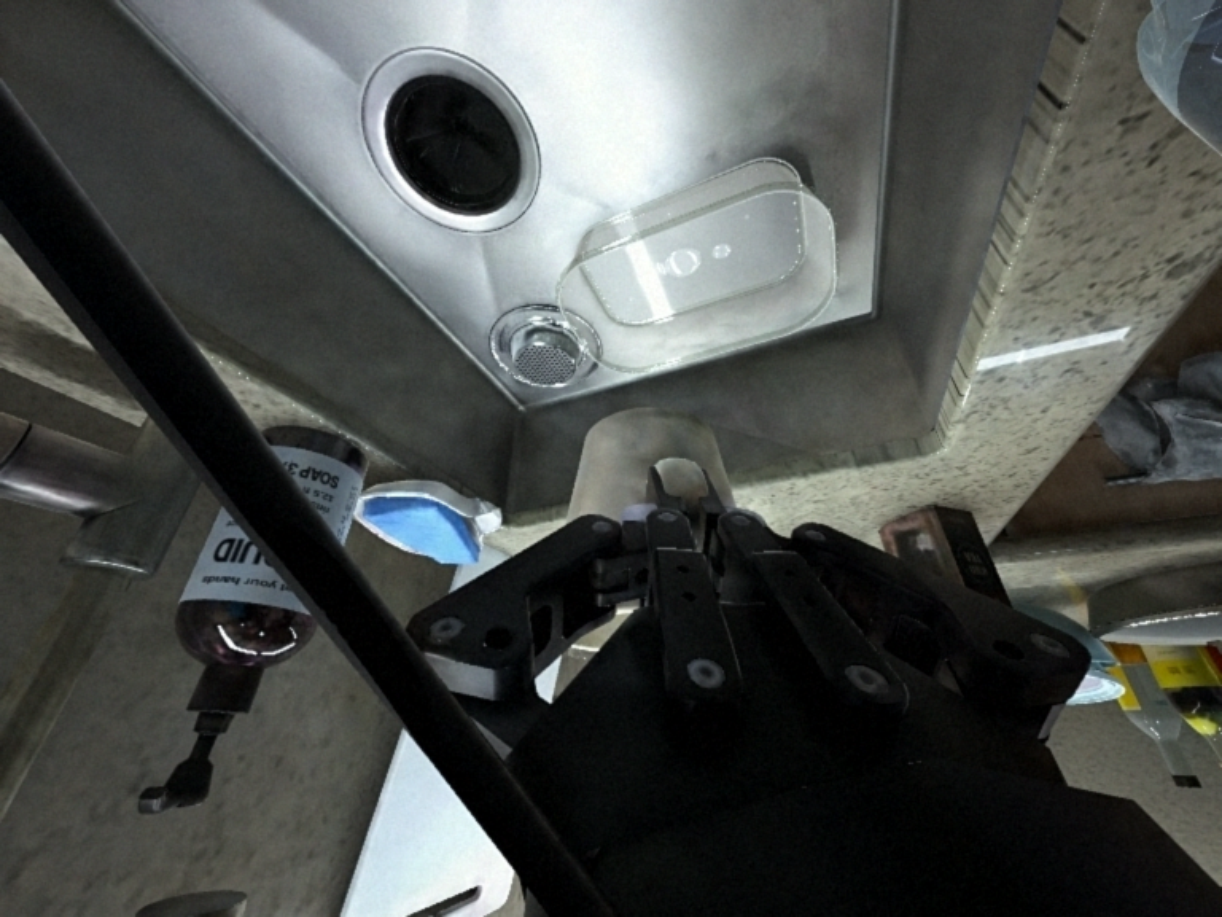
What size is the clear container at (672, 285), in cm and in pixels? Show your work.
Physical size ~ 20.7 cm
Opposite edges: (569, 327), (836, 220)
Size in pixels = sqrt((836 - 569)**2 + (327 - 220)**2) = 288 px
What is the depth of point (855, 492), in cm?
41.2
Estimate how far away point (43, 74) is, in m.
0.218
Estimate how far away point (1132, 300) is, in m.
0.227
